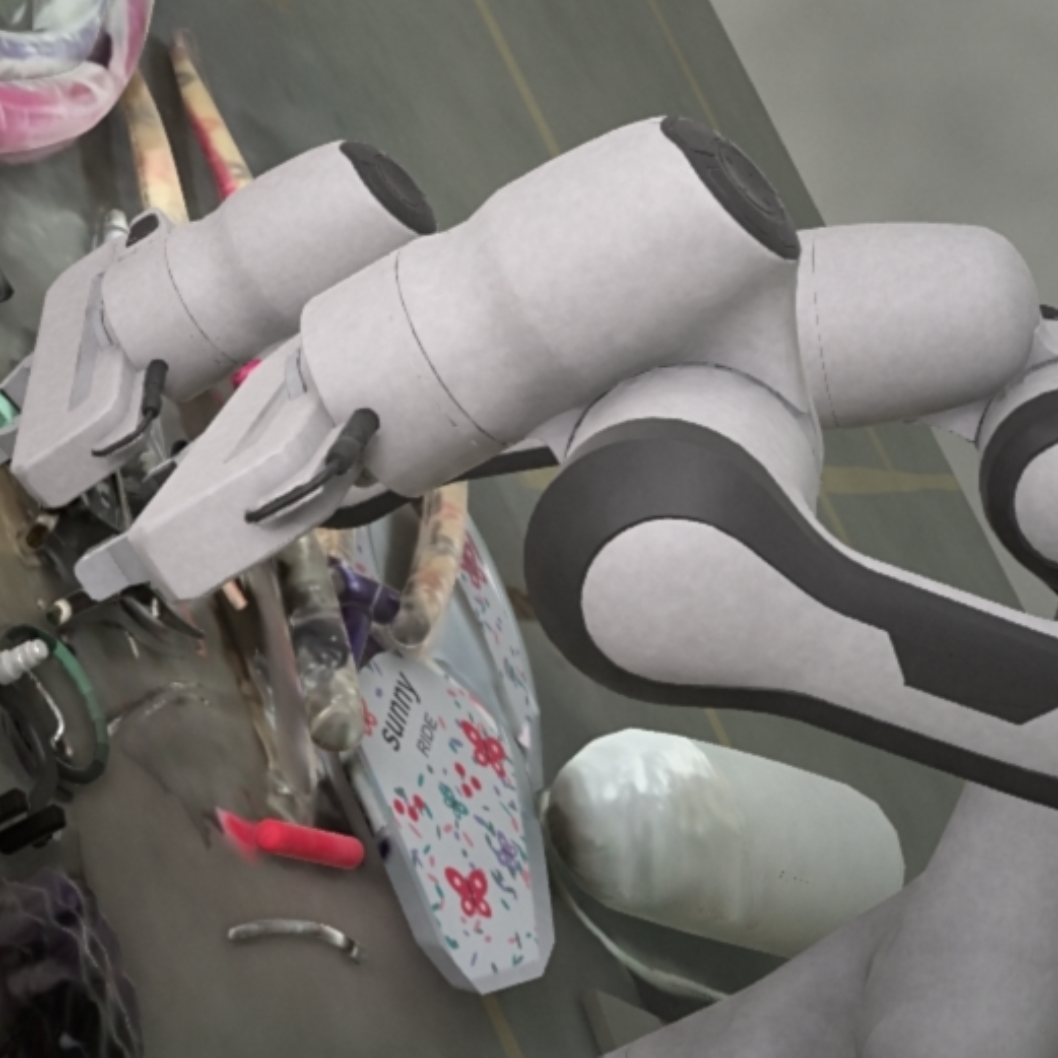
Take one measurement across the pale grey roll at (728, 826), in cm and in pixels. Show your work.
Real span: about 14.3 cm
Opposite edges: (699, 935), (749, 753)
Span in the image = sqrt((749 - 699)^2 + (935 - 753)^2) = 189 px
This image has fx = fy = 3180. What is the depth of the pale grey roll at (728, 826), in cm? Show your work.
Distance from the camera = focal length * real span / span in the image = 3180 * 14.3 / 189 = 240.6 cm
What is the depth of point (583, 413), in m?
1.21
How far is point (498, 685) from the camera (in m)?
2.34
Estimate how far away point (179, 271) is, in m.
1.76
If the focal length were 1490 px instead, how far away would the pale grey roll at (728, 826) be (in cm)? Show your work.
Distance from the camera = focal length * real span / span in the image = 1490 * 14.3 / 189 = 112.7 cm
